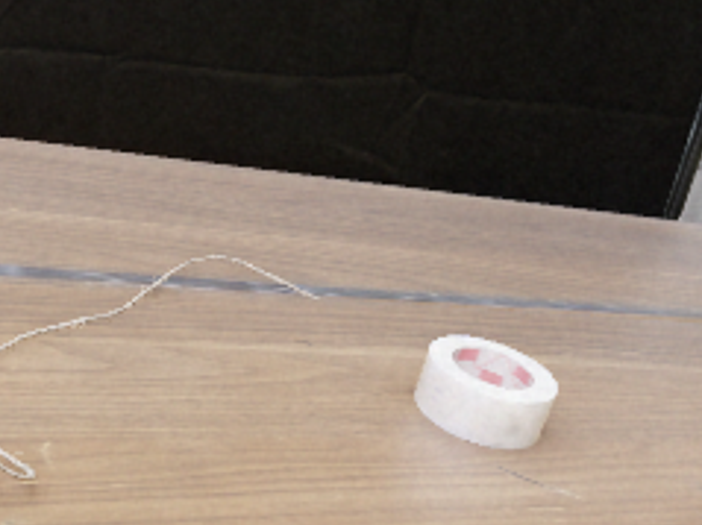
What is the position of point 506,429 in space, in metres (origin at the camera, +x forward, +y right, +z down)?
(0.430, 0.074, 0.082)

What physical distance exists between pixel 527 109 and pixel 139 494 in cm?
69.4

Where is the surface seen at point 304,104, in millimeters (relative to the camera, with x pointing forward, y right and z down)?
(797, -45, -144)

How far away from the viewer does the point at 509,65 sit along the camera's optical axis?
889 millimetres

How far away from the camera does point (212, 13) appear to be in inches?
28.45

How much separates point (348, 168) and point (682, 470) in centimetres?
45.8

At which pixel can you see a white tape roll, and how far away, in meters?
(465,403), 0.428 meters

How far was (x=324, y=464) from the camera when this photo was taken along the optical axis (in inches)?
14.94

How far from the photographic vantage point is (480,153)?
91.5 centimetres

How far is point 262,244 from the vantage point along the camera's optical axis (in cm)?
61.6

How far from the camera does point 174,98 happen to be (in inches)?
29.13

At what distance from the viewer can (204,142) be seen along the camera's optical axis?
2.524 feet

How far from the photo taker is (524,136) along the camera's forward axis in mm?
932
